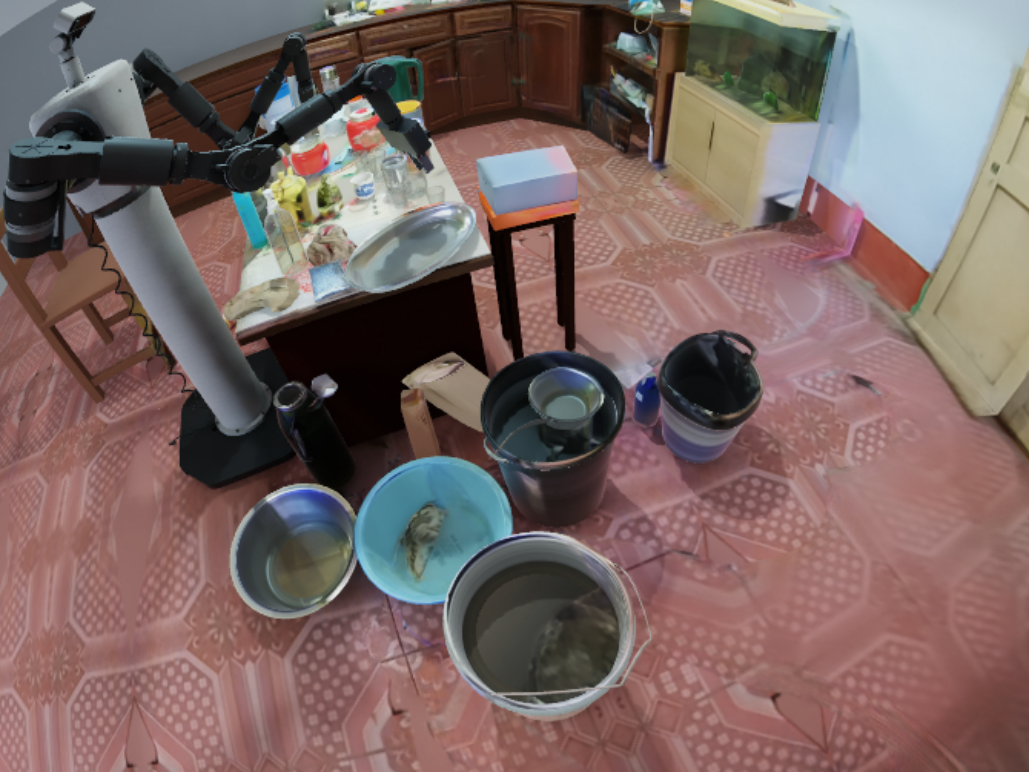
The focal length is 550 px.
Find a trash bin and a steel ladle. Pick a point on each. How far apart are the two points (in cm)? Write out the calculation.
Trash bin: at (699, 410), depth ≈ 126.1 cm
Steel ladle: at (573, 409), depth ≈ 125.6 cm
Gap in the image plane ≈ 29.0 cm
Depth gap = 126.1 - 125.6 = 0.5 cm
Distance = √(gap in the image plane² + depth gap²) = √(29.0² + 0.5²) = 29.0 cm
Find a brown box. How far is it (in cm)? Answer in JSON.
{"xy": [429, 442], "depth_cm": 138.9}
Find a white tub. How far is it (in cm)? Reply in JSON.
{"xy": [532, 653], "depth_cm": 91.9}
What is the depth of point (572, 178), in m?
1.239
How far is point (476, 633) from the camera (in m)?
0.934
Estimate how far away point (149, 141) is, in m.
0.619
